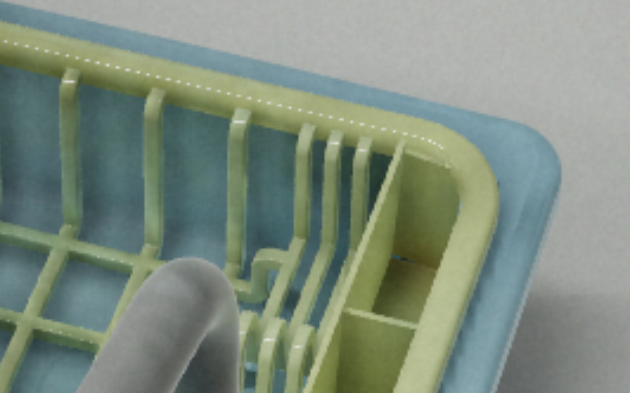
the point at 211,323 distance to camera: 37 in
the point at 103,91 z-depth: 47 in
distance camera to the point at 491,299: 45 in
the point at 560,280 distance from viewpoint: 50 in
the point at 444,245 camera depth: 46 in
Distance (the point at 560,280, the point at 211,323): 14 in
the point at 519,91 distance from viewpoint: 52 in
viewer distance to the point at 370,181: 47 in
